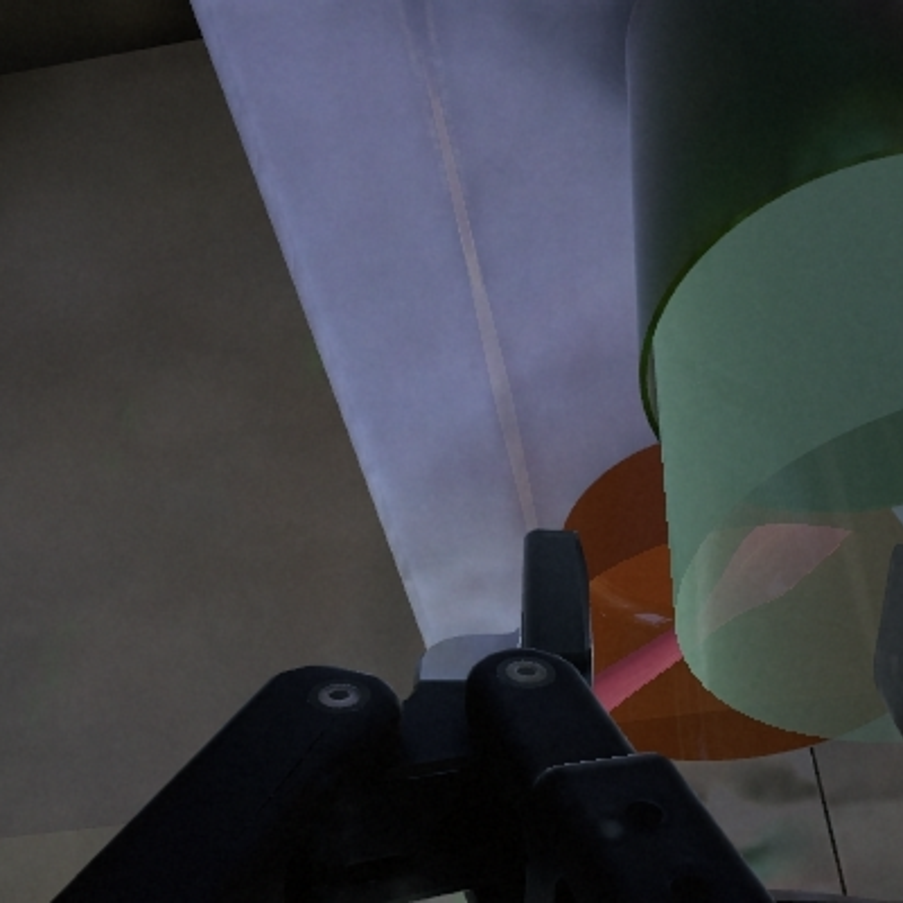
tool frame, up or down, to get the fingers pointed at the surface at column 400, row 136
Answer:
Up
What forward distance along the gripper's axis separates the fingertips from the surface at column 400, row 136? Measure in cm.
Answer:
12.8 centimeters
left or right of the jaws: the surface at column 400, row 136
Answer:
Left
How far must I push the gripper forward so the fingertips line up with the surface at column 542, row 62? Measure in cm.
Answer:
12.4 centimeters
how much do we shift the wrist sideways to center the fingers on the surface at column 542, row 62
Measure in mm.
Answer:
Left: 23 millimeters
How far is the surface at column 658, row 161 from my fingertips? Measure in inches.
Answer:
3.0 inches
